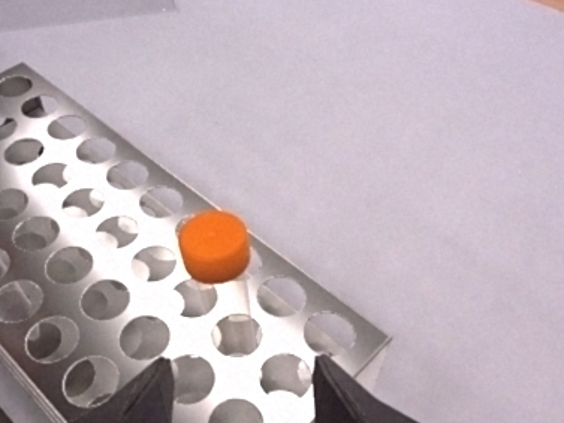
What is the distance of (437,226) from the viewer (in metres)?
0.348

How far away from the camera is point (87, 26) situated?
0.477m

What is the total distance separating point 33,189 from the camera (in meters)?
0.254

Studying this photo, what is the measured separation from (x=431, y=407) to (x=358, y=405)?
0.629 ft

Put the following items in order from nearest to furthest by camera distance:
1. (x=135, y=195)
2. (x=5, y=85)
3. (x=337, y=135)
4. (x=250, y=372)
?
(x=250, y=372), (x=135, y=195), (x=5, y=85), (x=337, y=135)

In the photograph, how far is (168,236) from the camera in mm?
239

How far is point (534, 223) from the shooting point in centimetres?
35.2

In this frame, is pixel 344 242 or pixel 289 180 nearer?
pixel 344 242

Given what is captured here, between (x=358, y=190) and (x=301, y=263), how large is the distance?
0.220 ft

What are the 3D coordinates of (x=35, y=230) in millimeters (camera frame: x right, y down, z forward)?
(-118, 9, 276)

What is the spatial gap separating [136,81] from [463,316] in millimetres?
278

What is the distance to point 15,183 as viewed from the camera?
256 mm

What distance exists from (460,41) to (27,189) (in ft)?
1.160

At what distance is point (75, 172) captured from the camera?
10.28 inches

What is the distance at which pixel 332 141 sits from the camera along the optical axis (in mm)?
395

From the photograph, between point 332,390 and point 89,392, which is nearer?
point 332,390

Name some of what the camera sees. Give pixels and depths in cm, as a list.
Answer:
- clear plastic tube rack (26, 6): 48.4 cm

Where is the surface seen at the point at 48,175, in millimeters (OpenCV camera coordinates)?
(-121, -18, 301)
